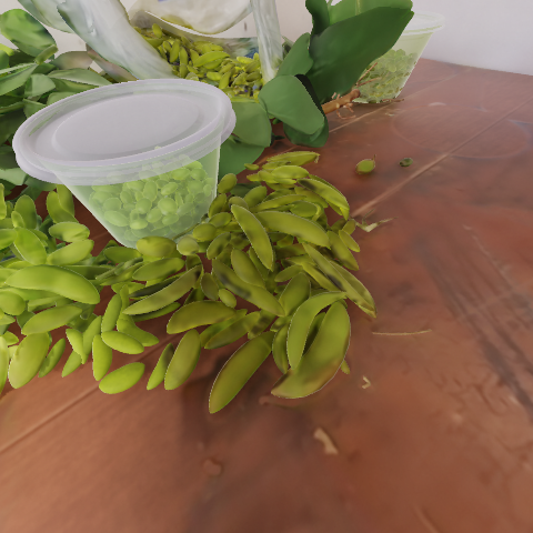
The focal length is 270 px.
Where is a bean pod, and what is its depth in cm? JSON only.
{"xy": [189, 318], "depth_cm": 13.0}
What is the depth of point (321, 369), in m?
0.118
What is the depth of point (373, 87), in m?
0.312
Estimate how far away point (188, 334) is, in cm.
12.8
